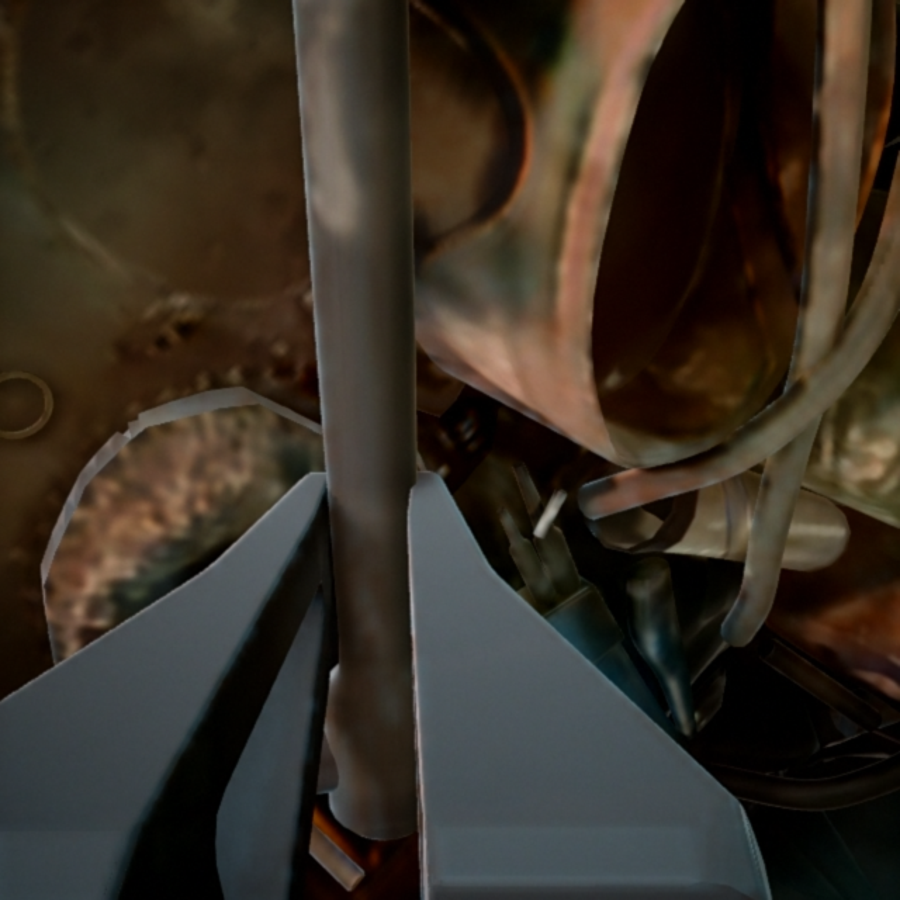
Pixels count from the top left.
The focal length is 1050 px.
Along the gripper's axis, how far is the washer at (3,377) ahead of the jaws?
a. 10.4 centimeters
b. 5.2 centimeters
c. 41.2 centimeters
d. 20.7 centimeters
d

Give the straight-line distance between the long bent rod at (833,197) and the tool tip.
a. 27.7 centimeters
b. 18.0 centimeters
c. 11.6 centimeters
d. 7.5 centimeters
a

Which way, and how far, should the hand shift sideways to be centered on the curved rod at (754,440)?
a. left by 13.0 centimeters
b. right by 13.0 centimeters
b

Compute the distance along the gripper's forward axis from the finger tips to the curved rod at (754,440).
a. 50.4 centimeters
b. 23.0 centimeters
b

